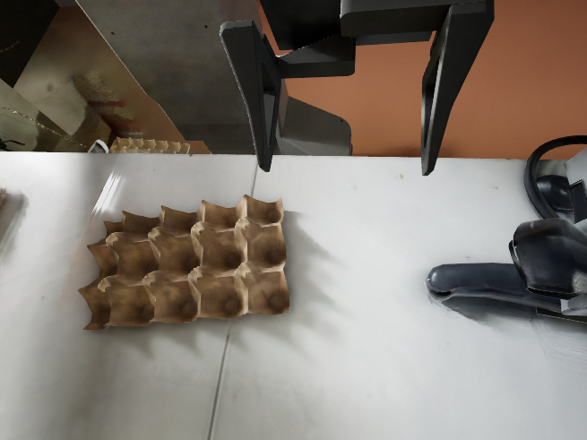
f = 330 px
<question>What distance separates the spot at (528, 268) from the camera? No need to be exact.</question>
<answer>23cm.</answer>
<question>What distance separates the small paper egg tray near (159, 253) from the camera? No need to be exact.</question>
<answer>35cm.</answer>
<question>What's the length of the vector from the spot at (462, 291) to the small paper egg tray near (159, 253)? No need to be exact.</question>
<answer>29cm.</answer>
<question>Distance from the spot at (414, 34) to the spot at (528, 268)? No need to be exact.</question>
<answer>17cm.</answer>
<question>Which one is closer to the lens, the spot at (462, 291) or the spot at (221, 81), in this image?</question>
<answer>The spot at (462, 291).</answer>
